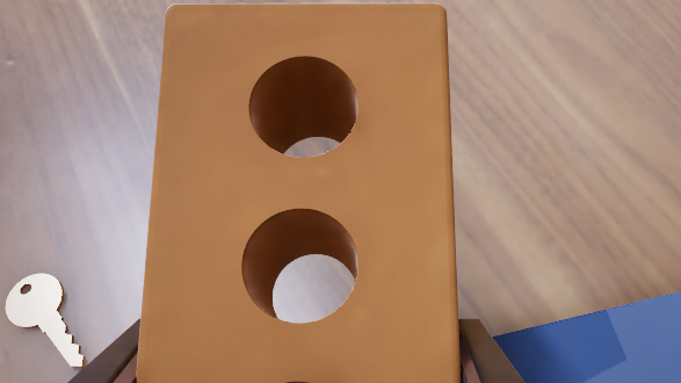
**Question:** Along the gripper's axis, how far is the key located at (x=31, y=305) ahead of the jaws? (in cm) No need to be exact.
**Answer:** 11

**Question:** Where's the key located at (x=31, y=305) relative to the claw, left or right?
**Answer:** left

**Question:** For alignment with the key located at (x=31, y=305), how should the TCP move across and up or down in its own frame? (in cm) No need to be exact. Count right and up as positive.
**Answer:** (-11, -3)

